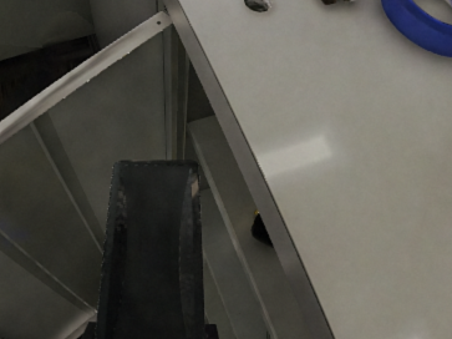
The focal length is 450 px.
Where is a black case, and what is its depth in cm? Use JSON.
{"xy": [161, 330], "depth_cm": 17.9}
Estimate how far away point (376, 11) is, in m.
0.383
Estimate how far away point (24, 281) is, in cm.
64.1
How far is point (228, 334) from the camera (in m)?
1.106
